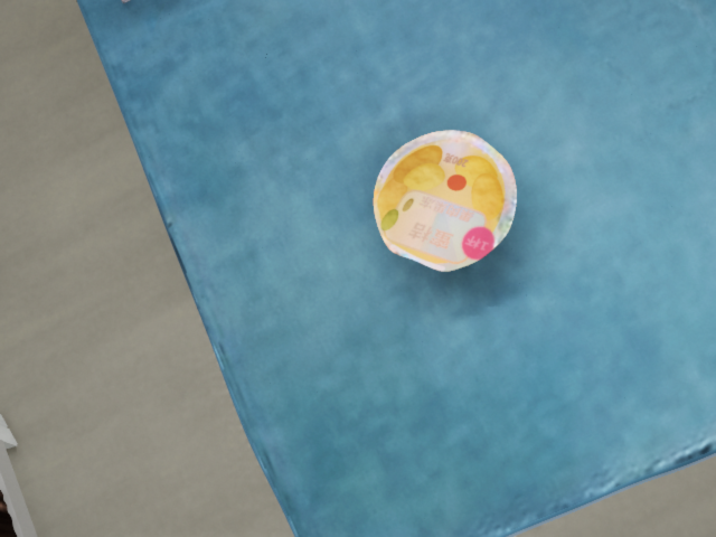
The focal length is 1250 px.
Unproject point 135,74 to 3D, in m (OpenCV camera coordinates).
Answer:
(-0.161, -0.140, 0.907)

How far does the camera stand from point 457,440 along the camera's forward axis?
791mm

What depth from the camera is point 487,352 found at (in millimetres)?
804

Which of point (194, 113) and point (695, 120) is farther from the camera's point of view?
point (194, 113)

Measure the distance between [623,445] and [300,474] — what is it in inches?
8.04

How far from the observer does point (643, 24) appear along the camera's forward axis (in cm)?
84.9

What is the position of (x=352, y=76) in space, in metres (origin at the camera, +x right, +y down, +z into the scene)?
(-0.004, -0.134, 0.876)

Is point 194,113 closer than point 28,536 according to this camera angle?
Yes

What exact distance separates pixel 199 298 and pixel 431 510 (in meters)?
0.212

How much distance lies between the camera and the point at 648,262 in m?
0.802

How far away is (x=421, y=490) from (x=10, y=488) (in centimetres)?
89.4

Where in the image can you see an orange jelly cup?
[433,223]

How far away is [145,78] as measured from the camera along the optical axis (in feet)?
2.968

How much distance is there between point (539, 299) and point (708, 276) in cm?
10.7

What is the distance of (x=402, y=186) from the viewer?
796 millimetres

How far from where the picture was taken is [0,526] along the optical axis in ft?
4.839

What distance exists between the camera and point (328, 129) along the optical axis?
868 mm

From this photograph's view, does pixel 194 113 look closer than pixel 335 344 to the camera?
No
